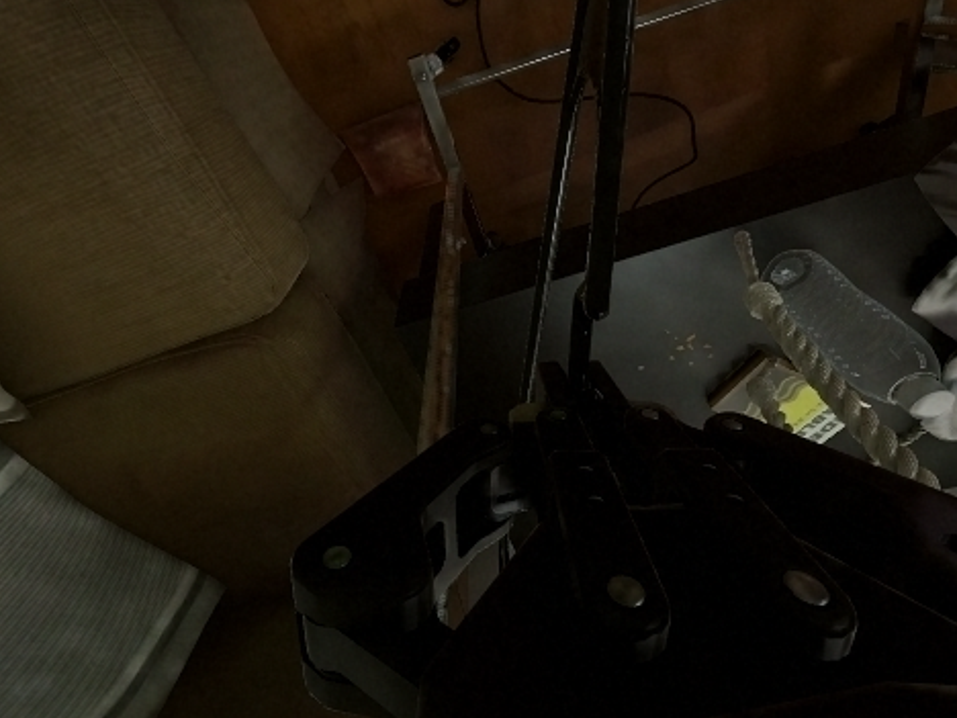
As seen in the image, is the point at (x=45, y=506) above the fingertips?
No.
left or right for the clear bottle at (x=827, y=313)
Right.
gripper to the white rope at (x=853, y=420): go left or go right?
Right.
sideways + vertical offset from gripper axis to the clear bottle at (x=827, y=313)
Right 27.6 cm, down 4.7 cm.
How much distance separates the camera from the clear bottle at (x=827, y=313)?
42.0 cm.
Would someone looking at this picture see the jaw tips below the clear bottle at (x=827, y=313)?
Yes.
